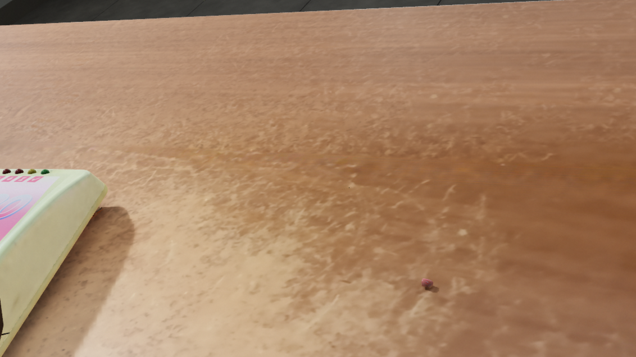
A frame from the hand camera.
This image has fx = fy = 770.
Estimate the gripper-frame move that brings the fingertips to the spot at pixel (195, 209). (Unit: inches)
1.9 left, 3.3 down, 10.8 forward
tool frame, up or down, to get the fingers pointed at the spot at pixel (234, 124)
down
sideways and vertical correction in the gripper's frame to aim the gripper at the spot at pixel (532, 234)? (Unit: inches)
3.6 right, 2.6 down
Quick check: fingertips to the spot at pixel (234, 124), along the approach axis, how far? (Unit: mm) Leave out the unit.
344
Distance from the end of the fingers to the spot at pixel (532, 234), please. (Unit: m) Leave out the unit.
0.229
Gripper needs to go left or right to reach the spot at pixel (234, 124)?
left
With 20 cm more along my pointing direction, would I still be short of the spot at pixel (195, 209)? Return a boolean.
true
